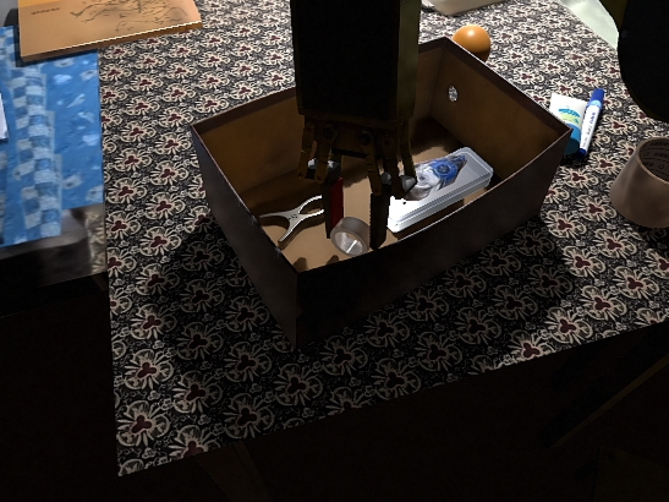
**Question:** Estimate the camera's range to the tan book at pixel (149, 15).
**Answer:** 30.7 inches

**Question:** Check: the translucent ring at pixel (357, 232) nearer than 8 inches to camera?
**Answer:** nope

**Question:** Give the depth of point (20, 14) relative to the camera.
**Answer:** 30.5 inches

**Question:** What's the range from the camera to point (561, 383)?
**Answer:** 45.6 inches

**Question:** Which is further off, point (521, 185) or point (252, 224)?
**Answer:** point (521, 185)

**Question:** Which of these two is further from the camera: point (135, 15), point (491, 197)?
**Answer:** point (135, 15)

